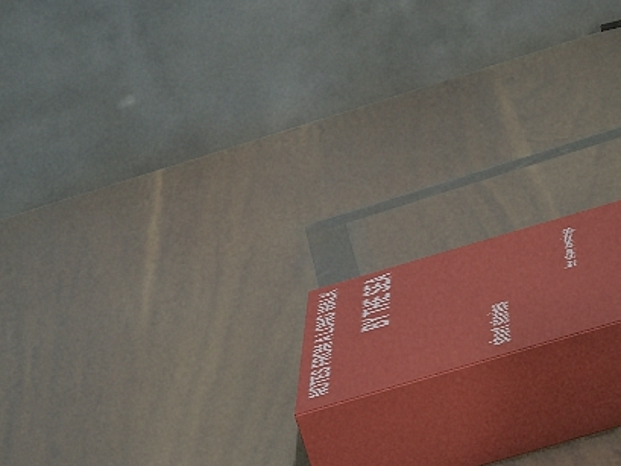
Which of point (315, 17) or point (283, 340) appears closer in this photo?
point (283, 340)

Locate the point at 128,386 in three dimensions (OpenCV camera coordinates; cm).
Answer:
(-7.2, 6.0, 151.0)

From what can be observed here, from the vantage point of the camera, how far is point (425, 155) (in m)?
1.741

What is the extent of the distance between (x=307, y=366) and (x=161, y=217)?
476 millimetres

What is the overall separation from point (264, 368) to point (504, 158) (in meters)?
0.252

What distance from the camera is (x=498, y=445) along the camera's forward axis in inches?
49.82

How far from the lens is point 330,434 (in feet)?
4.154

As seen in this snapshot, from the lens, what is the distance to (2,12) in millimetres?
1882

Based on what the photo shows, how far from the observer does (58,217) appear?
1.857m

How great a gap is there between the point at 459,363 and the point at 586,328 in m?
0.044

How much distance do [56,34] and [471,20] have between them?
20.3 cm

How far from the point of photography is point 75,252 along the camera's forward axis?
177.1 centimetres

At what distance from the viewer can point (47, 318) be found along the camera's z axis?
166.3cm

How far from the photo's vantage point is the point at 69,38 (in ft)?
6.186

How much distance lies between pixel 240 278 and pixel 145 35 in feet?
0.954

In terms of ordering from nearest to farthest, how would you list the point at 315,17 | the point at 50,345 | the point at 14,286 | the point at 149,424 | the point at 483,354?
the point at 483,354
the point at 149,424
the point at 50,345
the point at 14,286
the point at 315,17

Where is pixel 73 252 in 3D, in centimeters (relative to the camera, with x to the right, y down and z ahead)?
(-10.9, 0.9, 177.2)

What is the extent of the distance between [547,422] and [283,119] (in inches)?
25.65

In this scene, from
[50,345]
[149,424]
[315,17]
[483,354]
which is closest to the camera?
[483,354]

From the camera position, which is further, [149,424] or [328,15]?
[328,15]

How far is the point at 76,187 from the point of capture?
190.2cm

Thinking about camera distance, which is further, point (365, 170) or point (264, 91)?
point (264, 91)

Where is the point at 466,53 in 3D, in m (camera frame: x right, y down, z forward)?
(0.077, -0.088, 1.892)
